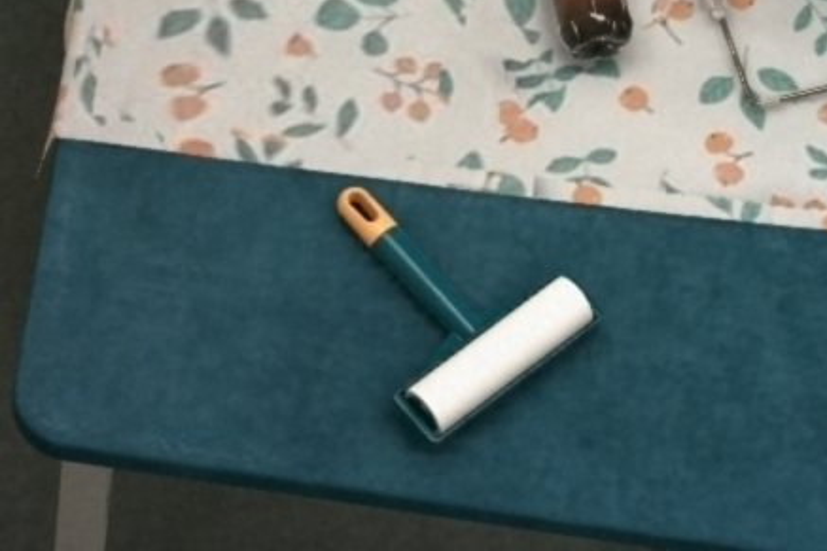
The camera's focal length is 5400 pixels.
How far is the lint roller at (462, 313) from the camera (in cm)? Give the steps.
True size: about 18.0 cm
Edge pixels: (389, 215), (516, 385)
Size in the image = sqrt((516 - 389)^2 + (385 - 215)^2) = 212 px
Depth = focal length * true size / size in the image = 5400 * 18.0 / 212 = 458.5 cm
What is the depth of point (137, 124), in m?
4.40
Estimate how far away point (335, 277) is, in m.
4.37
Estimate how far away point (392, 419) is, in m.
4.32
